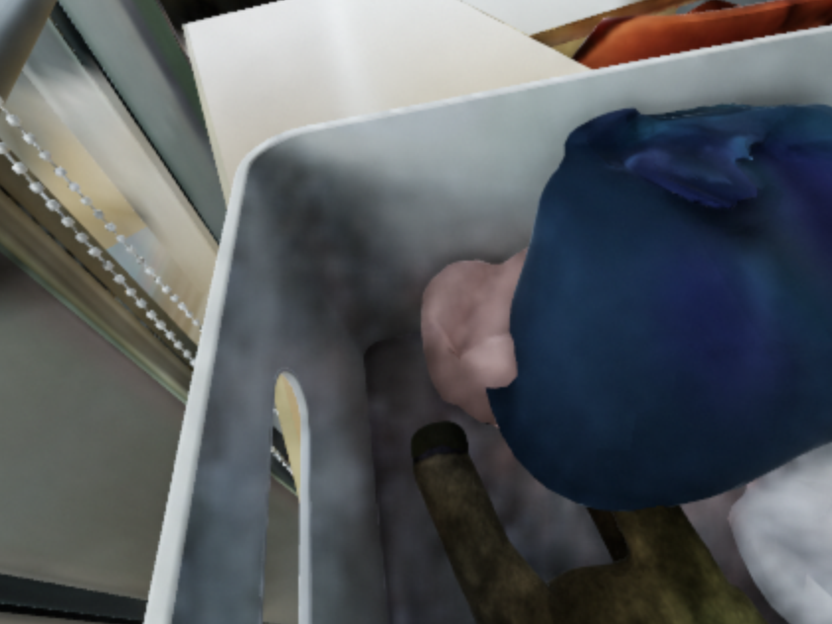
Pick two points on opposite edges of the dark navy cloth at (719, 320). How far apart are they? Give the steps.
True size ≈ 16.7 cm
Opposite edges: (719, 104), (719, 493)
Size in pixels = 493 - 104 = 389 px
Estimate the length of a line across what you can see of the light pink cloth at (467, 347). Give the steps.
True size ≈ 8.4 cm
Opposite edges: (463, 408), (475, 261)
Size in pixels = sqrt((475 - 463)^2 + (408 - 261)^2) = 147 px
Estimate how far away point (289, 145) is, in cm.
18.9
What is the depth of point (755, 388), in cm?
13.8
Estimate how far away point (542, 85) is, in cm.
19.7
